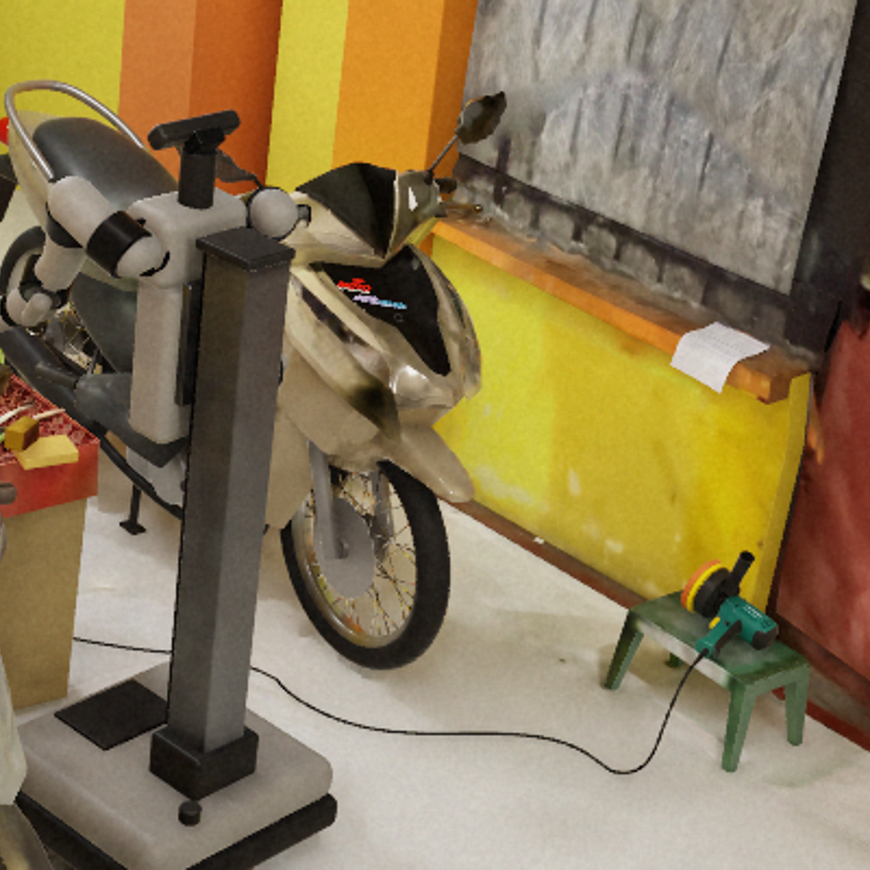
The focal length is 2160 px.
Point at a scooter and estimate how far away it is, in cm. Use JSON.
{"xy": [390, 301], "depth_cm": 438.2}
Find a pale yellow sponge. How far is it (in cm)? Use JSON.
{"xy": [48, 453], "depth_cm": 405.9}
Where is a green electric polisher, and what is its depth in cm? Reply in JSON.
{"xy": [705, 597], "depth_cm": 458.4}
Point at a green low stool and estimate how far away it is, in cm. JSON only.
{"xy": [753, 666], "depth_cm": 448.7}
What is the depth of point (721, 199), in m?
4.720
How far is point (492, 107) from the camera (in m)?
4.588
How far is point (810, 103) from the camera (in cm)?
450.6
